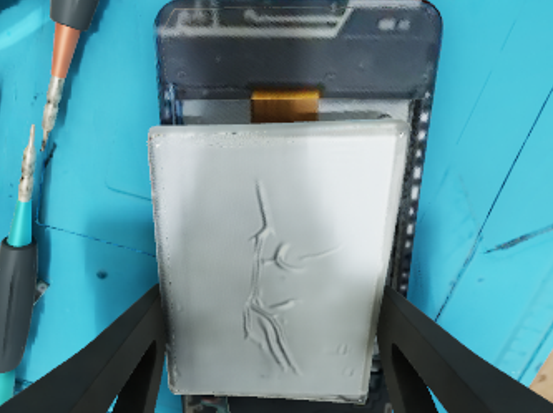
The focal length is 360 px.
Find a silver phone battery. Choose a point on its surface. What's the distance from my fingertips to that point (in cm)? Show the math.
Where the fingertips would meet: pixel (271, 300), depth: about 10.6 cm
Silver phone battery: pixel (304, 223), depth: about 8.9 cm
Ahead = object depth - fingertip depth = 8.9 - 10.6 = -1.7 cm
Right of the fingertips: about 0.7 cm
Down from the fingertips: about -2.6 cm
Total distance = sqrt(ahead^2 + right^2 + down^2) = sqrt((-1.7)^2 + 0.7^2 + (-2.6)^2) = 3.2 cm
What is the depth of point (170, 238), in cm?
9.0
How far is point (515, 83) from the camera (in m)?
0.101
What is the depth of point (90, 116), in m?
0.107
